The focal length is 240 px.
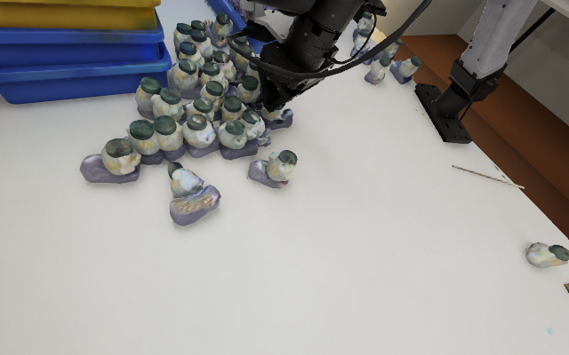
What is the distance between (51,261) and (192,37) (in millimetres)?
408

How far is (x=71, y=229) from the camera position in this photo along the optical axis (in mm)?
296

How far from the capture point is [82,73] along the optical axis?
35.4cm

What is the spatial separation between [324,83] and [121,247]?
0.513 metres

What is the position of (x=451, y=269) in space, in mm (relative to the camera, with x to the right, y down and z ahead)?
(272, 150, 397)

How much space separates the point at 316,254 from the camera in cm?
35.5

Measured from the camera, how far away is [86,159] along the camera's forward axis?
307 millimetres

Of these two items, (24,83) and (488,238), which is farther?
(488,238)

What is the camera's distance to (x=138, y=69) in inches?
15.12

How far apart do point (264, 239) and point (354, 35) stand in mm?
690

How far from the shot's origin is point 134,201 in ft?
1.089

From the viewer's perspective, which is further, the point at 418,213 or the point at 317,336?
the point at 418,213

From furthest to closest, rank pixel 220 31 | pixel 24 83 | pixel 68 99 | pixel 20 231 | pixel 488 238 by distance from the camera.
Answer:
pixel 220 31 > pixel 488 238 > pixel 68 99 > pixel 24 83 > pixel 20 231

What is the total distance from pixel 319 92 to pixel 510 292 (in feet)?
1.670

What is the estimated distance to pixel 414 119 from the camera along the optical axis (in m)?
0.597

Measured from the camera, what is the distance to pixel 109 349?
0.815ft

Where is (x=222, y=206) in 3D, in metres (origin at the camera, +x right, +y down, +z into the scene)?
(-0.091, 0.043, 0.359)
